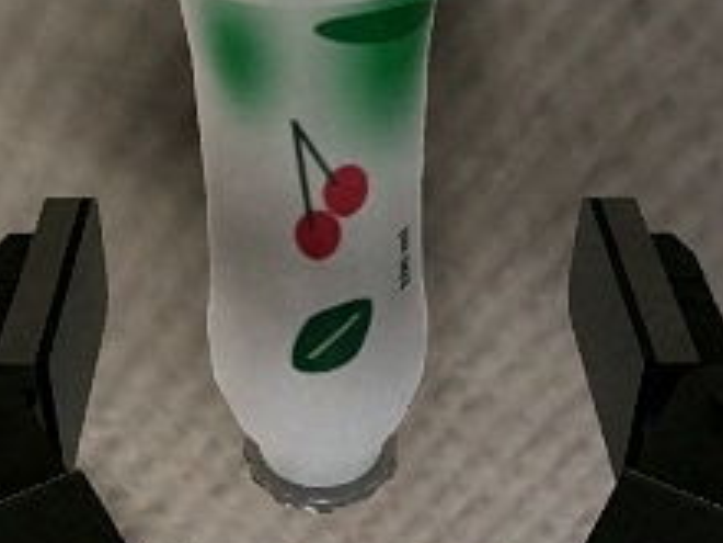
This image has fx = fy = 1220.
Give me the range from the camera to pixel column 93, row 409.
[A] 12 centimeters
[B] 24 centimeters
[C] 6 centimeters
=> B
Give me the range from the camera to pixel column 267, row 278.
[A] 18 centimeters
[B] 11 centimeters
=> A
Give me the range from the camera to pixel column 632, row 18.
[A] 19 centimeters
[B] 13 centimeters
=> A
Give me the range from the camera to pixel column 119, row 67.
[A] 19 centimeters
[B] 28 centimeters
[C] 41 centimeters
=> A
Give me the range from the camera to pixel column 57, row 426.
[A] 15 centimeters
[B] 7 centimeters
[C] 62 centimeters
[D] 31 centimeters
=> A
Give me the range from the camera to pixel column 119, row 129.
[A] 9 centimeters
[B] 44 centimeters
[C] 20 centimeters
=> C
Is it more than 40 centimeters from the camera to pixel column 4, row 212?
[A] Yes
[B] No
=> B
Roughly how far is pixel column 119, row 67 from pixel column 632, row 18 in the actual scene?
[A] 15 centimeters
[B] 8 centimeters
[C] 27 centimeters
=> B
